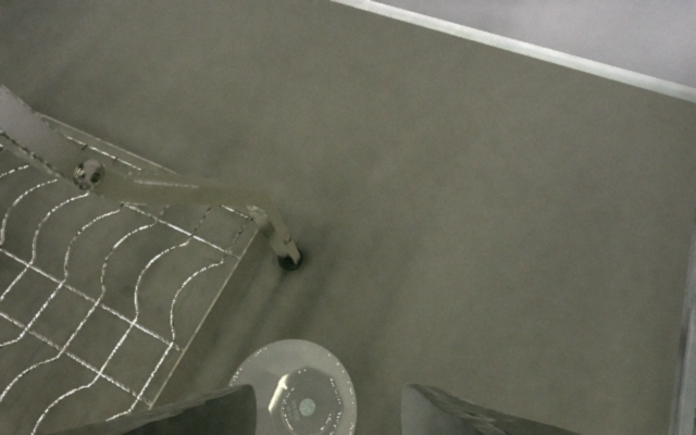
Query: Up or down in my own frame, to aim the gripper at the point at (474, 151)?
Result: Down
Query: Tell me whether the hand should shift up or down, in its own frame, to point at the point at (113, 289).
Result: Down
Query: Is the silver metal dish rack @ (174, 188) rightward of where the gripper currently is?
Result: No
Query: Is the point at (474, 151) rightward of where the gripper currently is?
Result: Yes
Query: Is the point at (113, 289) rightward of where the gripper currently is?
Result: No
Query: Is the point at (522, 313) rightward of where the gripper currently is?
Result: Yes
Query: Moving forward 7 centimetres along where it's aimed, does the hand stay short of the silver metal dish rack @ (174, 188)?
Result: Yes
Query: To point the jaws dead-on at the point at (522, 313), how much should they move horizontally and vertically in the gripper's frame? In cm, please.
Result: 16.0 centimetres right, 15.6 centimetres down
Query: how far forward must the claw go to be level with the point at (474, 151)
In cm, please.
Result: Approximately 34.9 centimetres
